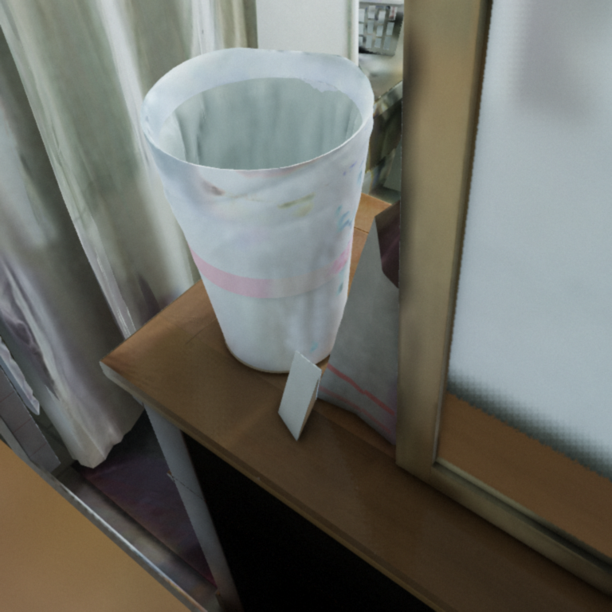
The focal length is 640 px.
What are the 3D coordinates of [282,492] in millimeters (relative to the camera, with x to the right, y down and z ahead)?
(-26, 206, 706)

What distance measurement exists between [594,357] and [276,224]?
30.6 cm

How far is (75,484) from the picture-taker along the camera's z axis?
5.625 ft

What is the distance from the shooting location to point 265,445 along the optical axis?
29.09 inches

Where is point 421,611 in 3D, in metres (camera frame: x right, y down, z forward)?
(0.126, 0.331, 0.692)

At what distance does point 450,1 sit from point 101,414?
1443 millimetres

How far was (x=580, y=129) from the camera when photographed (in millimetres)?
323

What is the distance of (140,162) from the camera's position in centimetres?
127.0

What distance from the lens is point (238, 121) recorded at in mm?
744

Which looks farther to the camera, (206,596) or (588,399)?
(206,596)

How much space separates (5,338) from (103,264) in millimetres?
243

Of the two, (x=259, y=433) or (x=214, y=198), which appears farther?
(x=259, y=433)

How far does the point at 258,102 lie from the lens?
73.3 cm

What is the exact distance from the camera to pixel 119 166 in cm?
124.5

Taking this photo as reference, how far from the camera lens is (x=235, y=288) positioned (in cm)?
69.1

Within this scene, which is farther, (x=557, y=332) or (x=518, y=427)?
(x=518, y=427)

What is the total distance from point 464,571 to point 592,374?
29.1cm
